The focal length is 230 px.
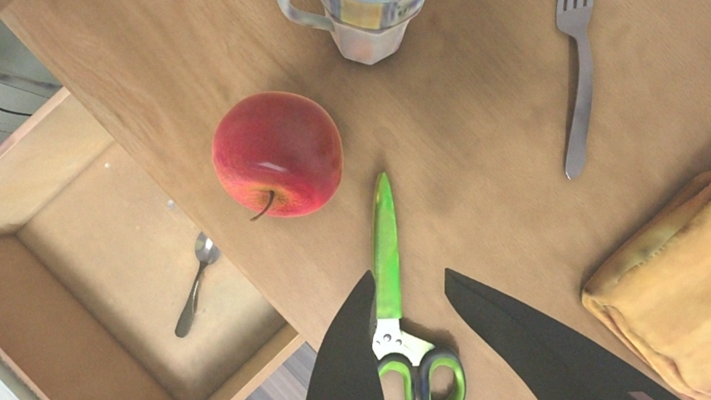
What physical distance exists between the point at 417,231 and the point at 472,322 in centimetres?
8.8

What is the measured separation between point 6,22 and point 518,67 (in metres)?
0.431

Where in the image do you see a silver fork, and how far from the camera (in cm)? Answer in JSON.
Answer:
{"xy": [569, 23], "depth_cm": 18.9}

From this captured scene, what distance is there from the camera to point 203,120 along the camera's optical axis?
0.633 feet

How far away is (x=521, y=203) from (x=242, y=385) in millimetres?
389

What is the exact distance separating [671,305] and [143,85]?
450 mm

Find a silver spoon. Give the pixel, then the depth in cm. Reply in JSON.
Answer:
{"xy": [207, 254], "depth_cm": 39.1}

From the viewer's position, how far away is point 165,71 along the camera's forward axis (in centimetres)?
19.2

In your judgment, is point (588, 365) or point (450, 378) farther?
point (450, 378)

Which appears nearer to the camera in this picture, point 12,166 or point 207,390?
point 12,166

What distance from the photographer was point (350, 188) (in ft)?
0.639

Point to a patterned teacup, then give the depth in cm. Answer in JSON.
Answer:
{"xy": [380, 12], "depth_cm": 12.7}

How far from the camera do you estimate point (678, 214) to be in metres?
0.181

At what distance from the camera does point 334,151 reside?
0.133m

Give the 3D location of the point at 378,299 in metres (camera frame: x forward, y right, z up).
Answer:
(0.172, 0.017, -0.072)

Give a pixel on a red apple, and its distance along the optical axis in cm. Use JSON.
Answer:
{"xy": [283, 151], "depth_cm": 11.3}

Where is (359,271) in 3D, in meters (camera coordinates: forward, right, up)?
(0.197, 0.004, -0.059)

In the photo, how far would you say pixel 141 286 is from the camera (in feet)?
1.295

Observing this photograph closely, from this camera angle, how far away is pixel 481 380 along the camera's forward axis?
0.654 feet

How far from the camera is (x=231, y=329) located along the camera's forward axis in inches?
15.71
